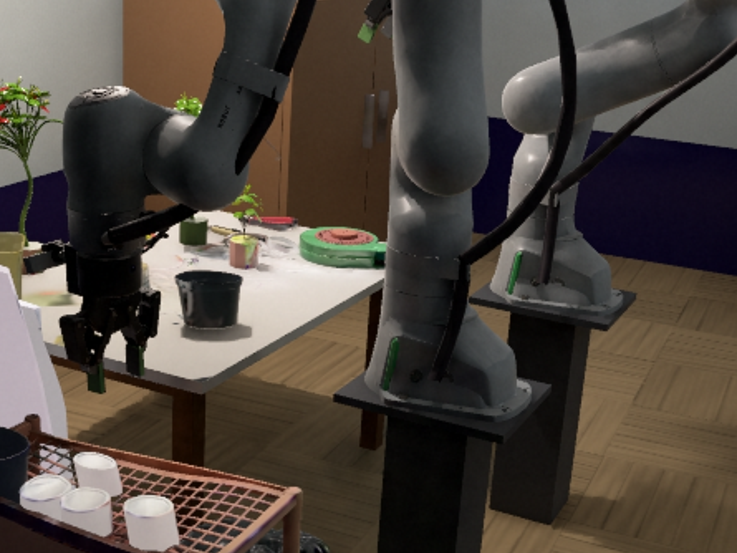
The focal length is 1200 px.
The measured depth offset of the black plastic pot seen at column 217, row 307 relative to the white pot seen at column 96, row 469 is 0.35 m.
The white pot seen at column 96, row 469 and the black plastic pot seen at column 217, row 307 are 0.41 m apart.
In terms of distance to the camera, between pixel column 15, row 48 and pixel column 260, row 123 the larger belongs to pixel column 15, row 48.
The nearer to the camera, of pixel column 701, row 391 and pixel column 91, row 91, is pixel column 91, row 91.
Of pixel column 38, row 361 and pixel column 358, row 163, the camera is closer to pixel column 38, row 361.
